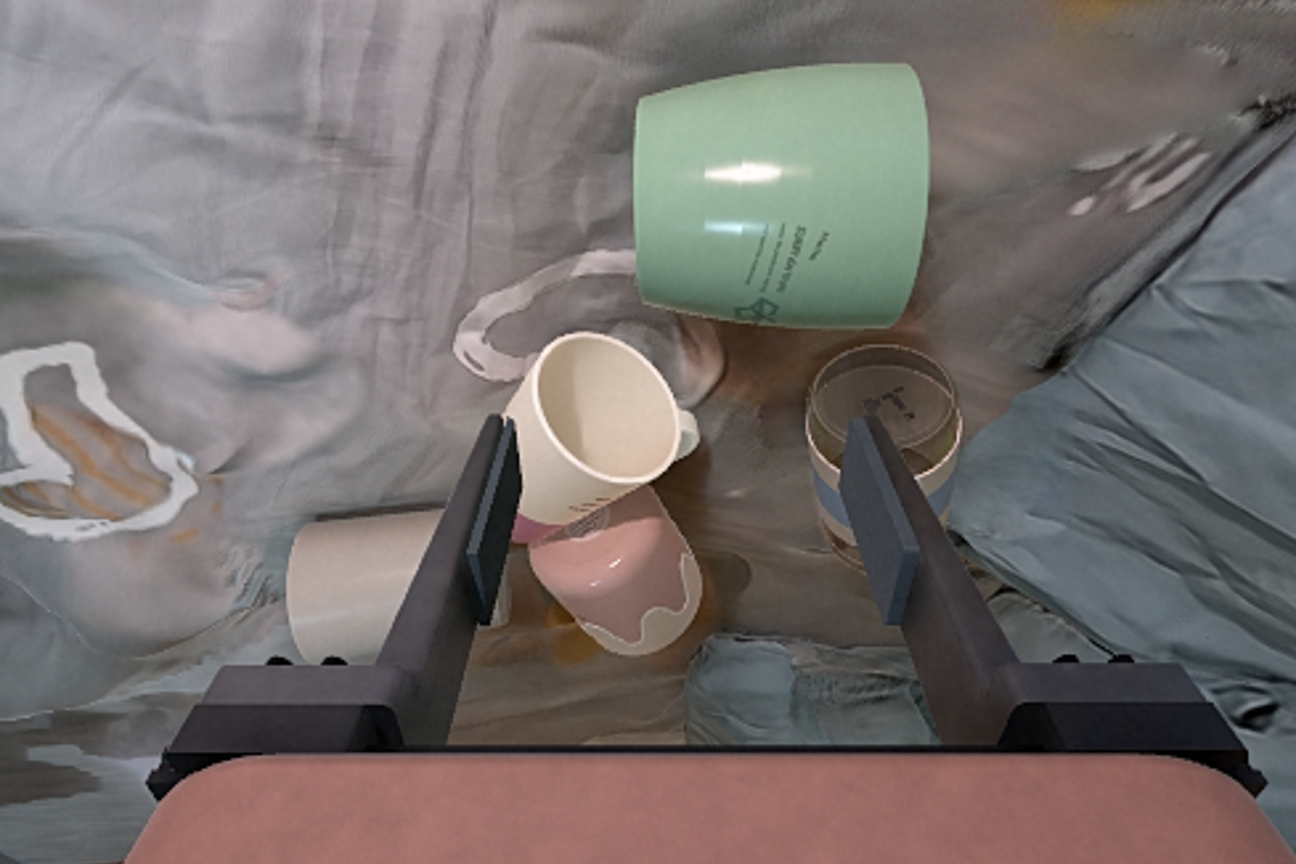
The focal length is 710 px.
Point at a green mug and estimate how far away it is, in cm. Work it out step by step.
Position in the image: (714, 237)
Edge pixels: (633, 196), (927, 196)
Span in the image = 927 - 633 = 294 px
Real span: about 8.9 cm
Depth = focal length * real span / span in the image = 710 * 8.9 / 294 = 21.5 cm
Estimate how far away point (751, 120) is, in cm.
21.8
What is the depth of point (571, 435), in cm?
40.9
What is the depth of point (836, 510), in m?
0.39
